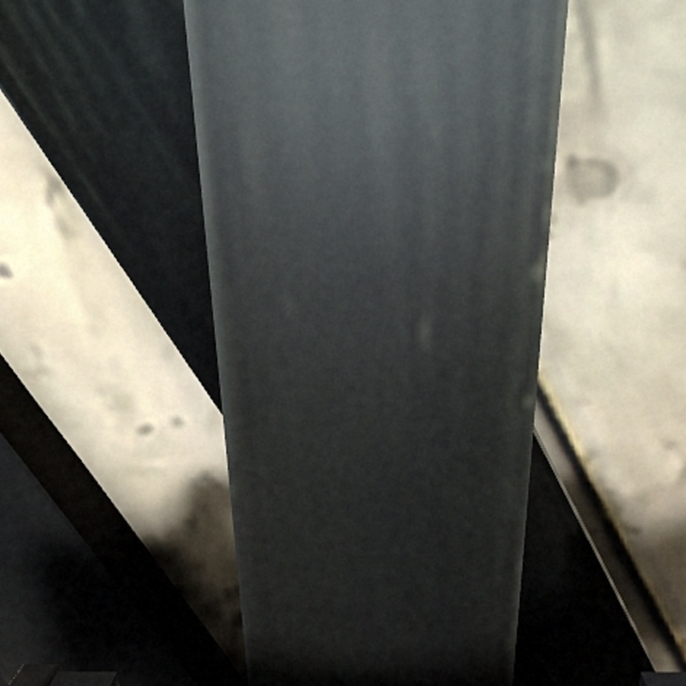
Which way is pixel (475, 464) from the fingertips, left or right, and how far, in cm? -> Right by 1.5 centimeters.
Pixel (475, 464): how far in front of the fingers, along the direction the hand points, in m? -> 0.020 meters.
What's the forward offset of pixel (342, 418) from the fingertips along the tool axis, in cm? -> 2.0 centimeters.
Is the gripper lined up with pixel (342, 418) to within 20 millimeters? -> No.
